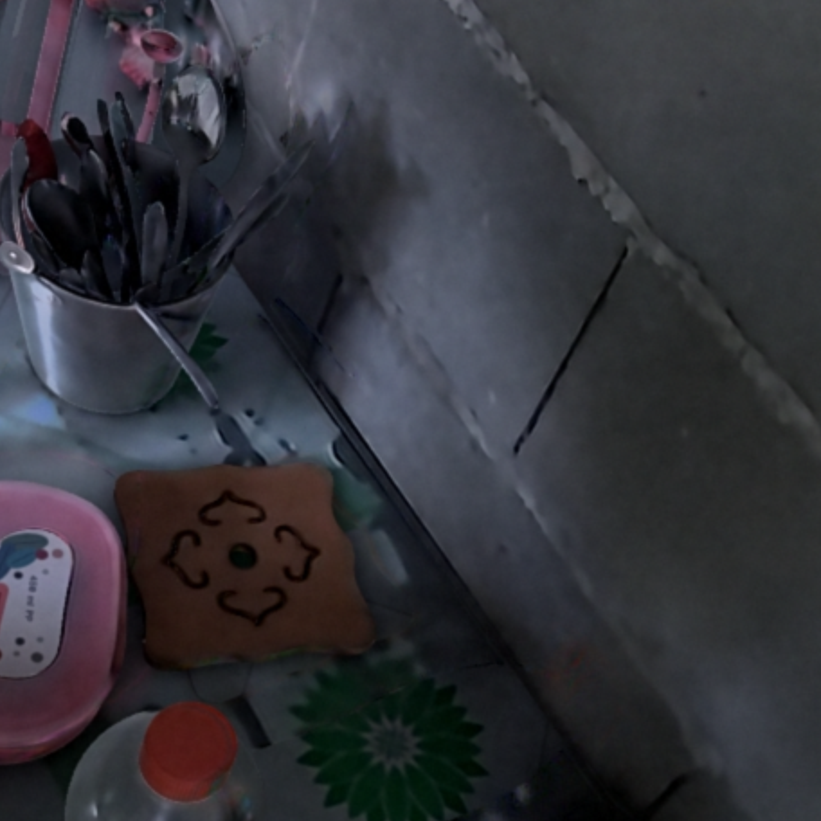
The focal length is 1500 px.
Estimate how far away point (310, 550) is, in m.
0.966
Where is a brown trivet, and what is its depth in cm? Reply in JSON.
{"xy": [225, 524], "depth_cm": 95.5}
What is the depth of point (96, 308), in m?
0.871
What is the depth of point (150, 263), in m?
0.846
